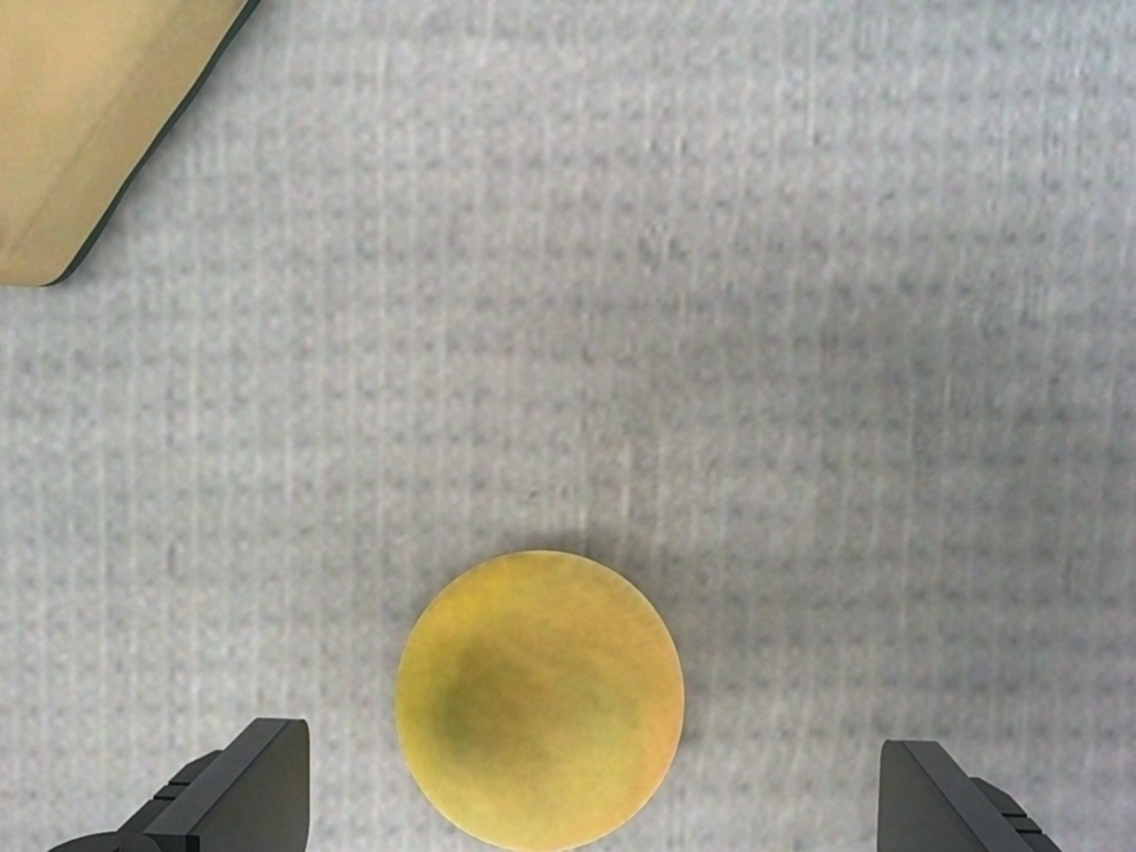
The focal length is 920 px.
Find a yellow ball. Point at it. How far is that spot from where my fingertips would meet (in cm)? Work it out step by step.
Where the fingertips would meet: at (591, 773), depth ~ 14.3 cm
Yellow ball: at (496, 691), depth ~ 17.3 cm
Forward = object depth - fingertip depth = 17.3 - 14.3 = 3.0 cm
Right of the fingertips ~ -1.7 cm
Down from the fingertips ~ -0.4 cm
Distance = sqrt(forward**2 + right**2 + down**2) = sqrt(3.0**2 + (-1.7)**2 + (-0.4)**2) = 3.5 cm
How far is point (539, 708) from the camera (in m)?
0.172
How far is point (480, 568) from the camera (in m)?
0.199
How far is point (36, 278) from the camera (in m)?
0.219
